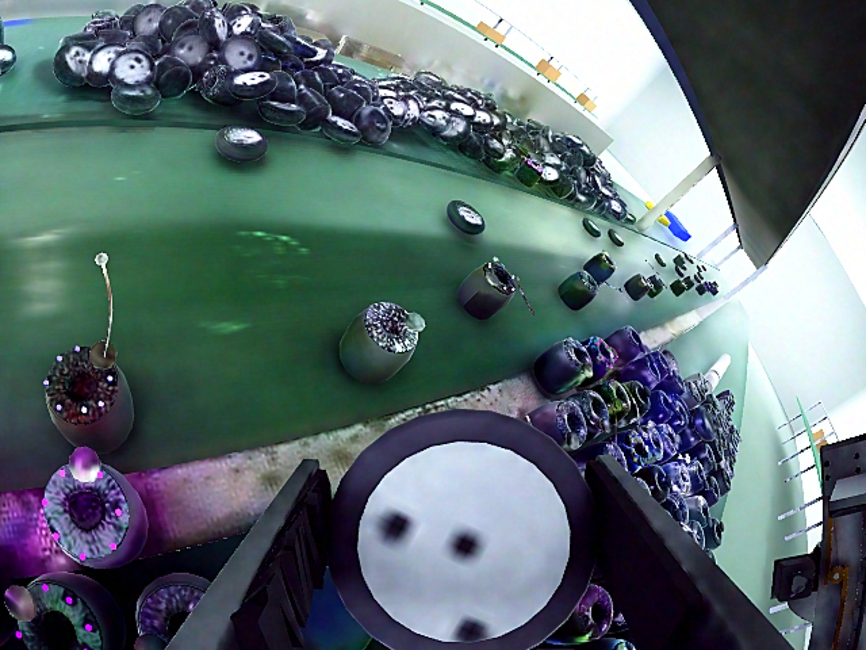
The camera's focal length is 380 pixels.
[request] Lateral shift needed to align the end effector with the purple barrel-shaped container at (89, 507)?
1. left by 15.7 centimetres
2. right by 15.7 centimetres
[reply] 1
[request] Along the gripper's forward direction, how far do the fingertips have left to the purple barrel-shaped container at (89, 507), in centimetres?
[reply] 1.6 centimetres
